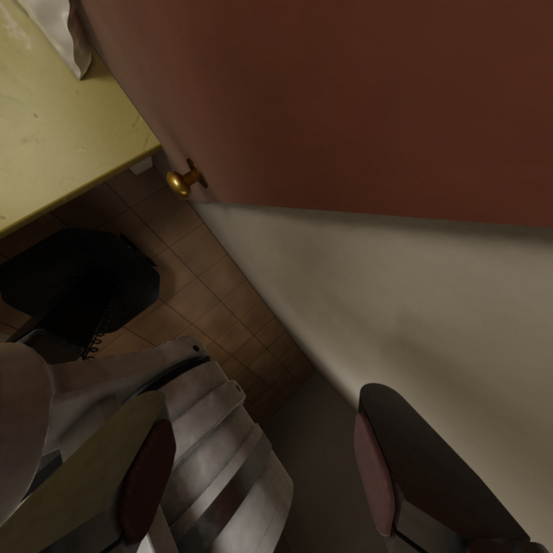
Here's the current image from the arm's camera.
Q1. Is the white plastic bag at pixel (49,12) further away from the camera than the surface at (40,439)? Answer yes or no.
A1. Yes.

Q2. Is the surface at (515,100) further away from the camera than the surface at (526,514)? Answer yes or no.
A2. No.

Q3. Is the surface at (139,317) further away from the camera than the surface at (90,168)? Answer yes or no.
A3. Yes.

Q4. Taking depth into account, what's the distance between the surface at (40,439) and the surface at (526,514) (inches)?
A4. About 28.3 inches.

